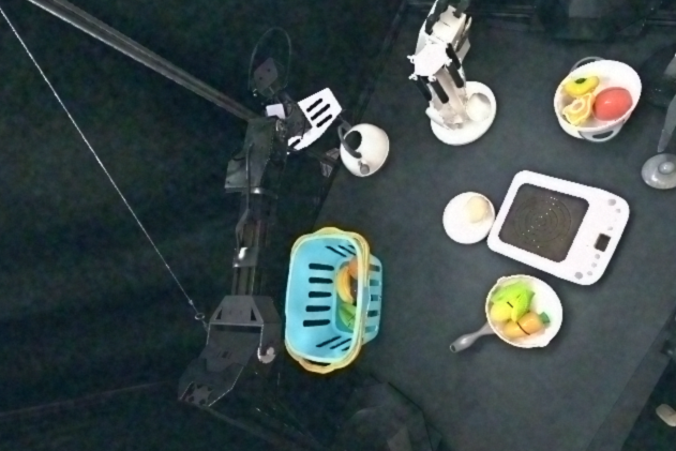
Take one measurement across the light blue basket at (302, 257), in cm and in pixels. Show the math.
Real size ≈ 27.4 cm
Edges: (329, 371), (337, 228)
Size in the image = √((337 − 329)² + (371 − 228)²) = 143 px
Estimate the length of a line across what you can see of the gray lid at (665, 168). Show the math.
Real size ≈ 5.6 cm
Edges: (665, 153), (665, 188)
Size in the image = 188 − 153 = 35 px
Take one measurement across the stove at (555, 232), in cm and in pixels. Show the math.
Real size ≈ 15.5 cm
Edges: (541, 269), (576, 183)
Size in the image = √((576 − 541)² + (269 − 183)²) = 93 px
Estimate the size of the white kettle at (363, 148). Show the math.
Real size ≈ 12.0 cm
Edges: (339, 148), (390, 148)
Size in the image = 390 − 339 = 51 px
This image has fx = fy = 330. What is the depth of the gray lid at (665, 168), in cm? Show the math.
Depth = focal length × real size / size in the image = 330 × 5.6 / 35 = 52.8 cm
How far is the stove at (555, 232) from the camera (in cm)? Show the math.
Depth = focal length × real size / size in the image = 330 × 15.5 / 93 = 55.0 cm
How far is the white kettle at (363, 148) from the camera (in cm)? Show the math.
Depth = focal length × real size / size in the image = 330 × 12.0 / 51 = 77.6 cm
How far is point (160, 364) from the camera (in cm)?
69.9
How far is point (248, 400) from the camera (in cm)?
34.6
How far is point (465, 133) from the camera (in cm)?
67.9
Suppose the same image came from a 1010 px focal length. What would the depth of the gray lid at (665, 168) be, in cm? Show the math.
Depth = focal length × real size / size in the image = 1010 × 5.6 / 35 = 161.6 cm
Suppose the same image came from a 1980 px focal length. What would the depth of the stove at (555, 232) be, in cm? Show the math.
Depth = focal length × real size / size in the image = 1980 × 15.5 / 93 = 330.0 cm
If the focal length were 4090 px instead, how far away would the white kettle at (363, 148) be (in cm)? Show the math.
Depth = focal length × real size / size in the image = 4090 × 12.0 / 51 = 962.4 cm
